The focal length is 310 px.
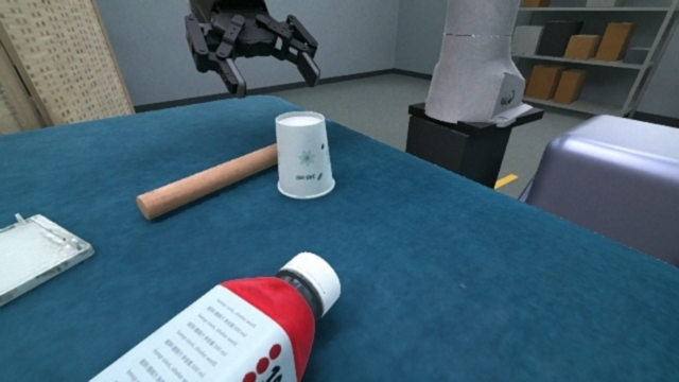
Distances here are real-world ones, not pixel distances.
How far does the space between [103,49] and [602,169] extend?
1.263 m

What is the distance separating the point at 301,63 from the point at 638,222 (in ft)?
1.573

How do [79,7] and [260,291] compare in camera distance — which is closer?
[260,291]

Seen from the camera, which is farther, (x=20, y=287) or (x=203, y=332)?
(x=20, y=287)

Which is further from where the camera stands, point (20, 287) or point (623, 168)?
point (623, 168)

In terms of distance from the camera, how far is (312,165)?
337mm

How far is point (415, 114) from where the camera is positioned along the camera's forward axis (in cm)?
62.9

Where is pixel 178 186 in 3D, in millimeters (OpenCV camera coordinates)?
(-171, -5, 326)

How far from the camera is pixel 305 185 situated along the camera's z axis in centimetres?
34.4

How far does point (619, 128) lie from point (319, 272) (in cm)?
54.1

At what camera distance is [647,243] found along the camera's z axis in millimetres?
400

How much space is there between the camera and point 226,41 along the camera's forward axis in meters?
0.329

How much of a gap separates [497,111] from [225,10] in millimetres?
466

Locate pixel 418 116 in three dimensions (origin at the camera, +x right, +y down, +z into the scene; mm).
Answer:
(161, -152, 623)

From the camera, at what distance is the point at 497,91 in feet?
1.699

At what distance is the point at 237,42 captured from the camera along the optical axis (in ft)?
1.131

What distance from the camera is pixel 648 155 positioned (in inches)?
15.27
